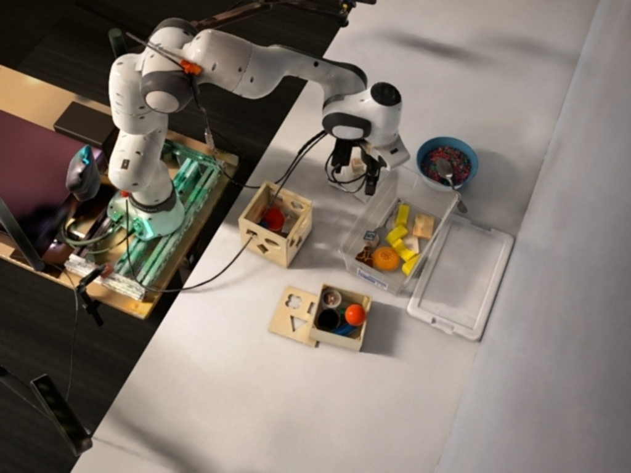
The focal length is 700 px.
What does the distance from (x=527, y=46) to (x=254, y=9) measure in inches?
36.33

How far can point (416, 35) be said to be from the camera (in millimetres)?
2324

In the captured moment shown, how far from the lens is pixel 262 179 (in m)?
2.017

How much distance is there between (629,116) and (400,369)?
977mm

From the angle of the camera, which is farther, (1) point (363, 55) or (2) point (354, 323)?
(1) point (363, 55)

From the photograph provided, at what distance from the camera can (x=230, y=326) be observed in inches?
70.30

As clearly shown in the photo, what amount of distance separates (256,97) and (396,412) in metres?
0.808

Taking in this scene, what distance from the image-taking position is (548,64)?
7.446 ft

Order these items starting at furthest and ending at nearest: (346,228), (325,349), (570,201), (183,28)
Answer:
(346,228), (325,349), (183,28), (570,201)

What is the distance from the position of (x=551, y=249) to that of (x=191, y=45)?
2.672 feet

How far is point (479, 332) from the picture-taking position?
1.776 metres

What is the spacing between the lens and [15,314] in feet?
9.611

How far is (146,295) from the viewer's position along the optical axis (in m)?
1.961

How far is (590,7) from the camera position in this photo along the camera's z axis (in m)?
2.411

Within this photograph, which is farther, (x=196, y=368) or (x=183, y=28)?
(x=196, y=368)

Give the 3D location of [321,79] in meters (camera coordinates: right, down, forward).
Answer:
(0.013, -0.361, 1.608)

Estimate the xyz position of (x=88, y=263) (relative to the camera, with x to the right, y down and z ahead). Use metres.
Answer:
(-0.635, 0.075, 1.963)
